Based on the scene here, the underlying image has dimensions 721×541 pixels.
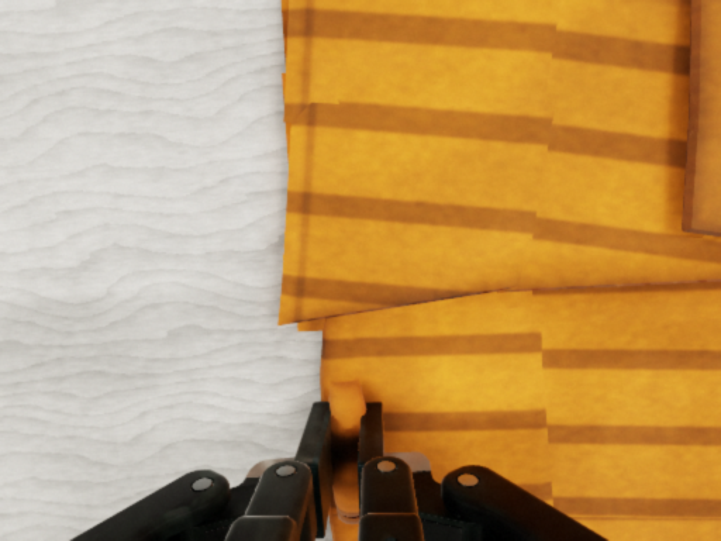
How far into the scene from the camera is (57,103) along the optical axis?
0.15 meters

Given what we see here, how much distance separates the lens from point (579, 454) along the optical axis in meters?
0.16

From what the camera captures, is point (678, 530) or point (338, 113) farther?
point (678, 530)

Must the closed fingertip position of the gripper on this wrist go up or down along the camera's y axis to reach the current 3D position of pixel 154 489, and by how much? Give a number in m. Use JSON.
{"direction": "down", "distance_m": 0.025}

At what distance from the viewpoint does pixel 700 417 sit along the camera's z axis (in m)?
0.16

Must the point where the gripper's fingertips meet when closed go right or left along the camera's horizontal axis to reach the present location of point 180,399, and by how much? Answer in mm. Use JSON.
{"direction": "left", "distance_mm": 59}

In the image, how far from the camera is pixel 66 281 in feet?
0.53

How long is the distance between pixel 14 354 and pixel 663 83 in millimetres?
223

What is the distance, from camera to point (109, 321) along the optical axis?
6.45 inches

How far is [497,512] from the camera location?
97 mm

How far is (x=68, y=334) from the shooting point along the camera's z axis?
165 millimetres

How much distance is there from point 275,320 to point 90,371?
67 millimetres

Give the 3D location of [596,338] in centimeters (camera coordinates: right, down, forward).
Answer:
(7.5, 2.2, 15.4)

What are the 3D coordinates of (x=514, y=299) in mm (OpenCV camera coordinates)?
(49, 9, 153)

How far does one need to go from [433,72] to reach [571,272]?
0.237 ft

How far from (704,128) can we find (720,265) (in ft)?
0.14

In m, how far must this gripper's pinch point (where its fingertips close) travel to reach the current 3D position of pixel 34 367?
0.11

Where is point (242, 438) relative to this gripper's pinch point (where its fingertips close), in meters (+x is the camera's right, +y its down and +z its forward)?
(-0.038, 0.005, 0.009)

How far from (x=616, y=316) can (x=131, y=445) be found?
0.556 feet

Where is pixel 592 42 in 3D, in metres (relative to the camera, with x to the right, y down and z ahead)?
(0.065, -0.064, 0.136)

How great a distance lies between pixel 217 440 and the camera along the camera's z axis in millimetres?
169

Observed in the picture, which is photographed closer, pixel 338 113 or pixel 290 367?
pixel 338 113

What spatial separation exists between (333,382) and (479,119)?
0.09m

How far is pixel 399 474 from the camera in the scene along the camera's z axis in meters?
0.11

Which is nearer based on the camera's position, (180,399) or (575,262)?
(575,262)
